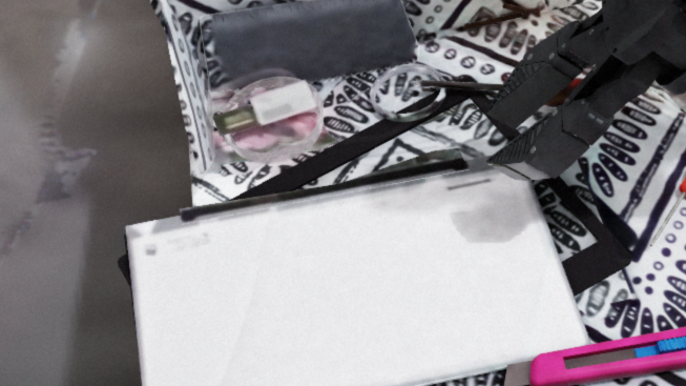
> Check the length of the grey pouch near <299, 32>. Report lengths in cm. Just the number.
17.8
> the depth at the clear tape roll near <407, 117> (cm)? Just the number.
76.0
> Looking at this photo, what's the depth of the grey pouch near <299, 32> (cm)? Just the number.
77.2
> What's the distance between the grey pouch near <299, 32> and the white rectangular block near <291, 102> (cm)? Just the number.
6.0
